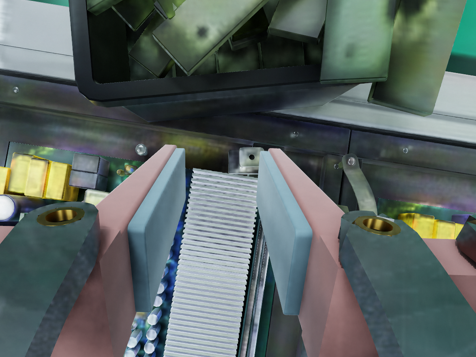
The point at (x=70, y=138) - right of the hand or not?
no

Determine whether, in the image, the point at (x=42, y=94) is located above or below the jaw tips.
above

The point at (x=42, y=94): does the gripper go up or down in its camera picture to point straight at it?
up

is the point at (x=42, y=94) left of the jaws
yes

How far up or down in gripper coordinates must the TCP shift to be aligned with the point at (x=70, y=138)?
down by 0.014 m

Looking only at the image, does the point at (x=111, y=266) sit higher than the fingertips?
no

